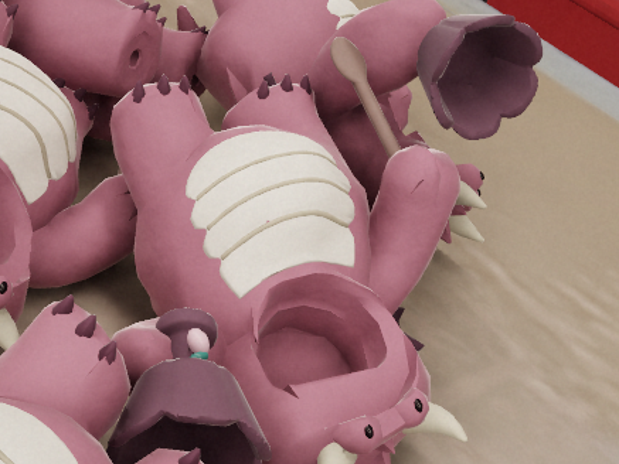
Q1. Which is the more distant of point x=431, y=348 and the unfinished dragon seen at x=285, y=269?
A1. point x=431, y=348

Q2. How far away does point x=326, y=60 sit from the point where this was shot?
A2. 25.2 centimetres

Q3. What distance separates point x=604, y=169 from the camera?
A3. 33.5 centimetres

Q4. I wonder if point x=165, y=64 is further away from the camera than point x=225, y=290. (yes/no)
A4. yes

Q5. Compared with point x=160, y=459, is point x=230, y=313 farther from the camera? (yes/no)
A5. yes

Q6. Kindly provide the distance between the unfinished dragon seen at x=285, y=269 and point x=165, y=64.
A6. 7.8 centimetres

